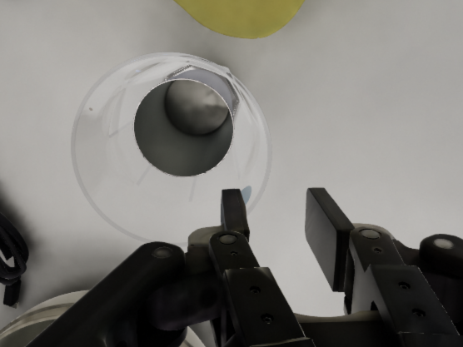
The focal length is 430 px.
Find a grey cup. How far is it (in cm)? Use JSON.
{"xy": [200, 121], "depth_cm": 33.8}
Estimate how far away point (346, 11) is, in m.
0.324
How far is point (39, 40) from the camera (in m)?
0.342
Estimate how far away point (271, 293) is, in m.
0.094
